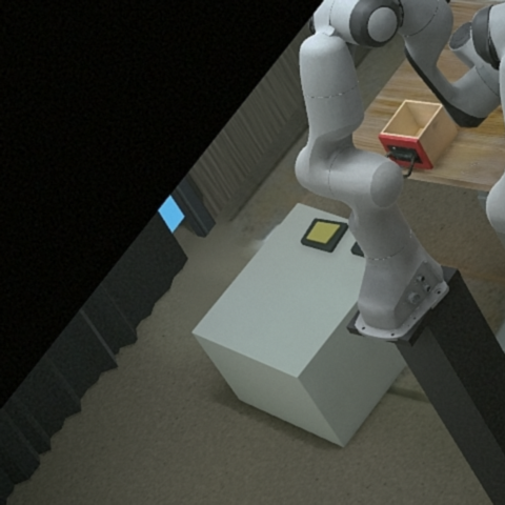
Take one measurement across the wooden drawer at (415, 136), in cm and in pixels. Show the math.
True span ≈ 14.4 cm
Edge pixels: (391, 118), (441, 155)
Apparent span = sqrt((441 - 391)^2 + (155 - 118)^2) = 62 px
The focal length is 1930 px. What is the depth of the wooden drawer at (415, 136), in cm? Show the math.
Depth = focal length * true span / apparent span = 1930 * 14.4 / 62 = 448.3 cm
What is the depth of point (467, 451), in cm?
438.6
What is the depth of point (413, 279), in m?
3.98
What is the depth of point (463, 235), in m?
5.51
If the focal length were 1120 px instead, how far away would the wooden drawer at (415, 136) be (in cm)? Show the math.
Depth = focal length * true span / apparent span = 1120 * 14.4 / 62 = 260.1 cm
